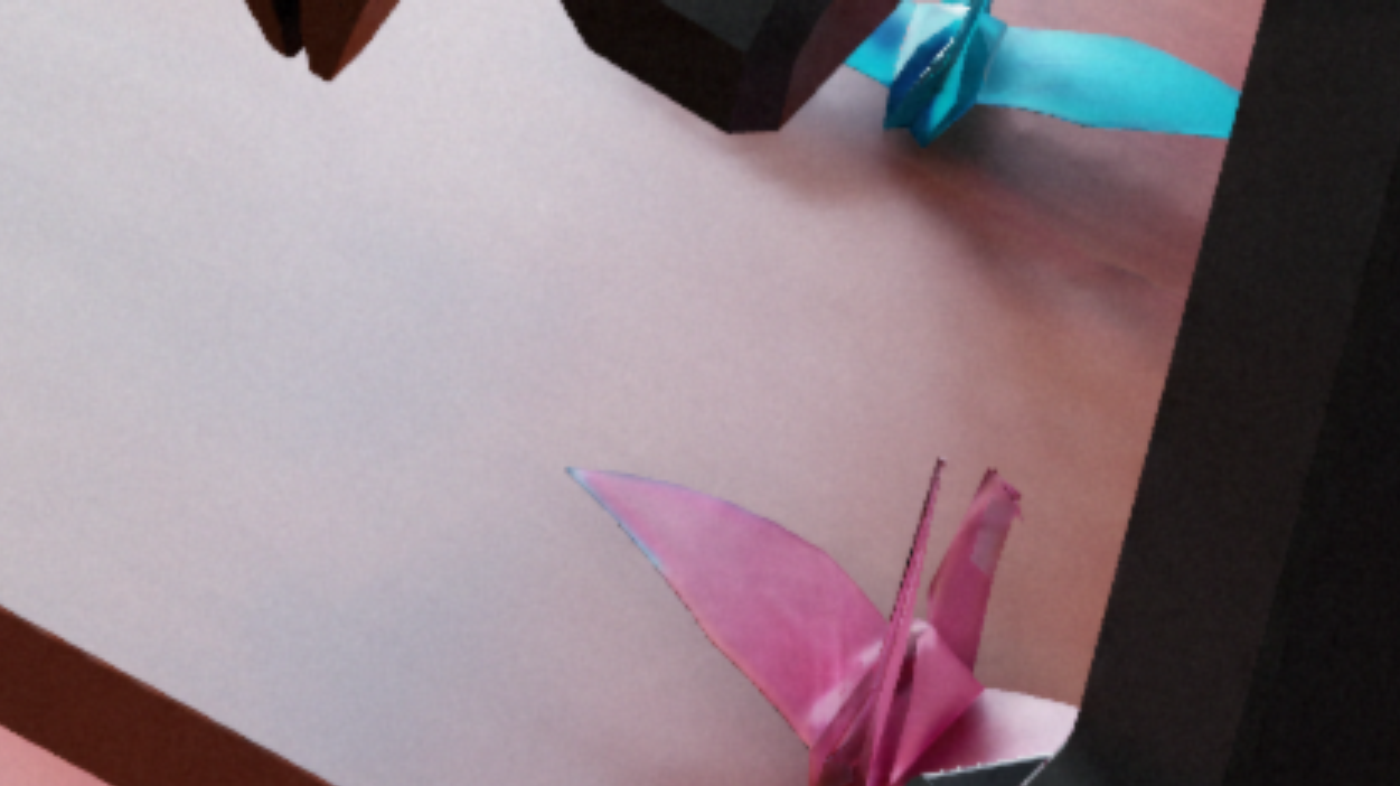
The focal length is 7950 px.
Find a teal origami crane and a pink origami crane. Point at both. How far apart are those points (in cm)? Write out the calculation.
Teal origami crane: at (1102, 82), depth ≈ 141.5 cm
Pink origami crane: at (861, 713), depth ≈ 124.6 cm
Gap in the image plane ≈ 12.4 cm
Depth gap = 141.5 - 124.6 = 16.9 cm
Straight-line distance = √(gap in the image plane² + depth gap²) = √(12.4² + 16.9²) = 21.0 cm
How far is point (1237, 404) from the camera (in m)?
0.96
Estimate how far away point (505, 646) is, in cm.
128.0
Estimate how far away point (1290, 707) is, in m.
0.97
